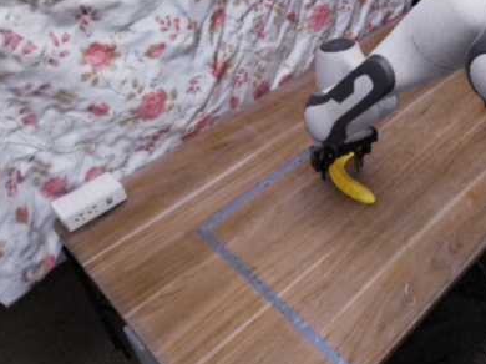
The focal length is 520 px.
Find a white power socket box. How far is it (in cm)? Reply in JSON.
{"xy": [101, 187], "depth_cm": 117.1}
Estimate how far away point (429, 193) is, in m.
1.174
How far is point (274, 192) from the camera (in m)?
1.200
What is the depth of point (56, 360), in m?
1.824
